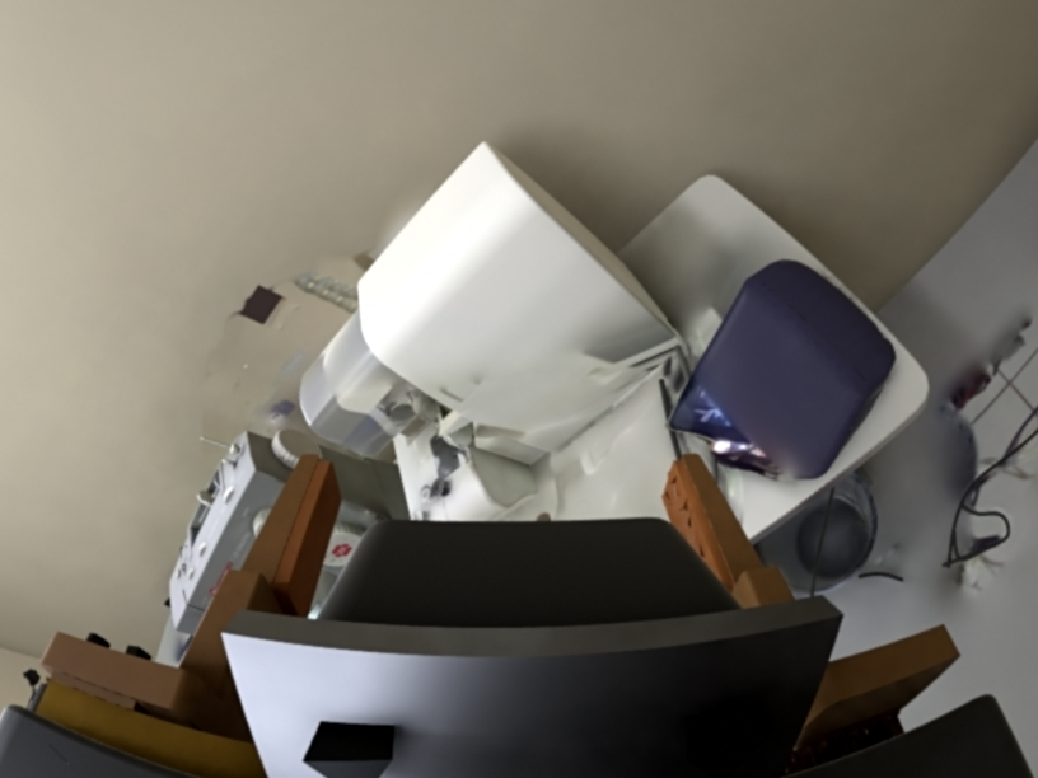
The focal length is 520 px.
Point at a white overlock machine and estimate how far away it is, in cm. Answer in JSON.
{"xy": [439, 342], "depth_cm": 47.6}
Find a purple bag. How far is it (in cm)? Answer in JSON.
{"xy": [789, 341], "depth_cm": 41.2}
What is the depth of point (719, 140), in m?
0.605
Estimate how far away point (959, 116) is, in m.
0.636
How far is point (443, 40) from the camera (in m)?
0.446
